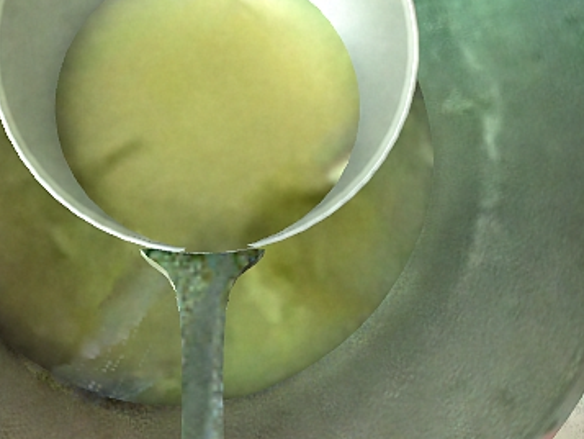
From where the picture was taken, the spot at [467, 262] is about 7.5 inches away.
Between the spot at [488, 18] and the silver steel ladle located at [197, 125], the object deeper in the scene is the spot at [488, 18].
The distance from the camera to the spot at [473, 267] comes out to 7.4 inches.
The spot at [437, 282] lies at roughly 7.7 inches from the camera.
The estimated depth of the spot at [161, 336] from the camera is 7.2 inches.
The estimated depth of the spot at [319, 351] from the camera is 7.8 inches.
